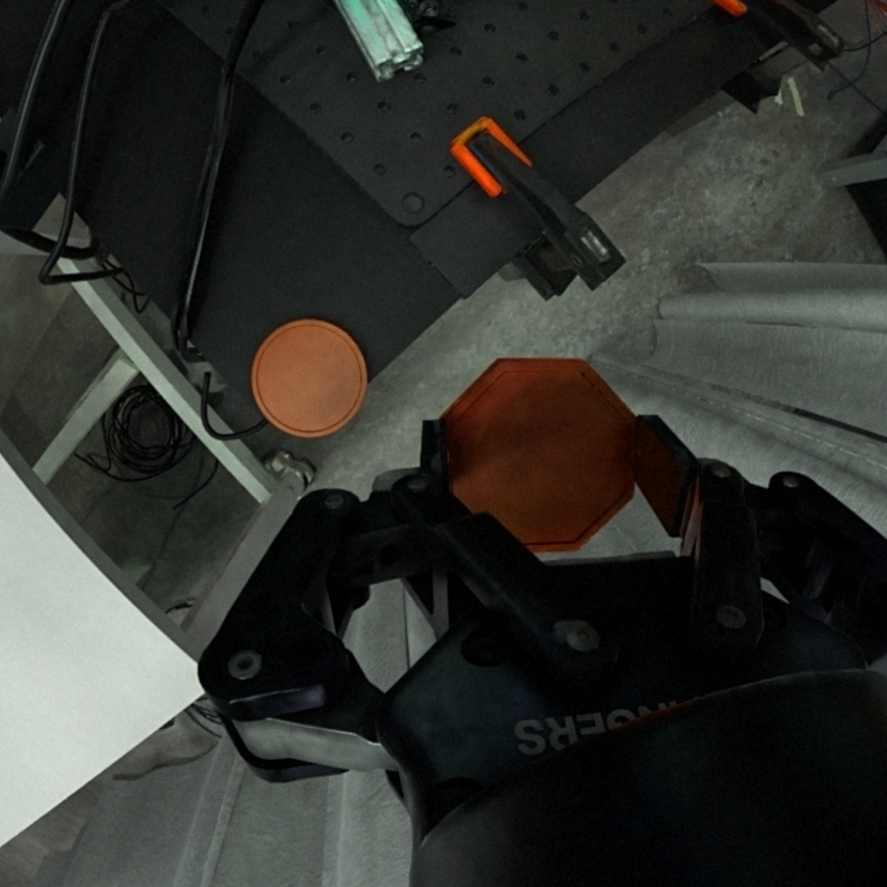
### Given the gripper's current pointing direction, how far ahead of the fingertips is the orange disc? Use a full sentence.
Moving straight along its axis, the tool tip reaches the level of the orange disc after 12.7 centimeters.

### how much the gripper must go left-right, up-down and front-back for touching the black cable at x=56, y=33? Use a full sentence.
Your fingertips get to the black cable at x=56, y=33 if you move the hand 24.9 centimeters to the left, 20.3 centimeters up and 12.3 centimeters forward.

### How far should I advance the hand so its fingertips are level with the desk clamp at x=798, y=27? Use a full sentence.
The forward distance from the fingertips along the gripper's axis to the desk clamp at x=798, y=27 is 14.8 centimeters.

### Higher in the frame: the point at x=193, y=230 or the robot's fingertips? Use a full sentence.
The point at x=193, y=230 is higher in the frame.

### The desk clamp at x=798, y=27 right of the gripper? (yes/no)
Yes.

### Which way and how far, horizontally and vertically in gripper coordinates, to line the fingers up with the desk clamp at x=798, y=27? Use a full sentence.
The sideways and vertical offset from the gripper's axis to the desk clamp at x=798, y=27 is 19.3 centimeters to the right and 21.3 centimeters up.

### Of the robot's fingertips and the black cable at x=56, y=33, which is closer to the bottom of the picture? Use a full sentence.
The robot's fingertips are closer to the bottom edge than the black cable at x=56, y=33.

